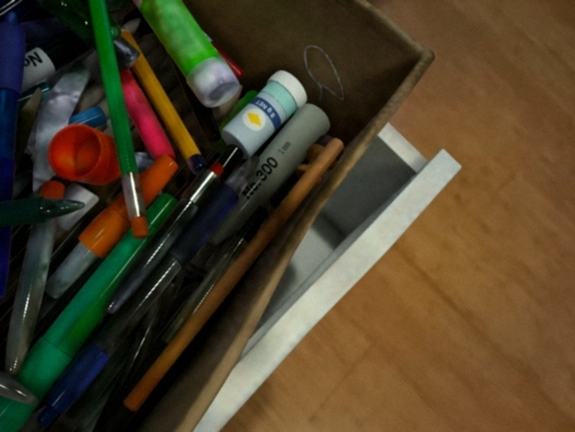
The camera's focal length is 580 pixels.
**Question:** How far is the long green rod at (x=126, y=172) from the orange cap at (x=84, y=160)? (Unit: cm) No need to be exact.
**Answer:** 4 centimetres

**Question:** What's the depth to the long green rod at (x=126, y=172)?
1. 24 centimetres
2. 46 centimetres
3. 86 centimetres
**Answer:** 1

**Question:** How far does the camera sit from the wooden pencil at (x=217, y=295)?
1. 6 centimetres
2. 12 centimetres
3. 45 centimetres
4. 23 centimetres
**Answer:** 4

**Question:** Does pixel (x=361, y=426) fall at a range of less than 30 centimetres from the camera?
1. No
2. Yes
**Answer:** 1

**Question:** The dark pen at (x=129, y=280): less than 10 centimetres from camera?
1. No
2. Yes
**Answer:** 1

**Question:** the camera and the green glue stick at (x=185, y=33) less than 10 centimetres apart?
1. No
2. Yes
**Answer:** 1

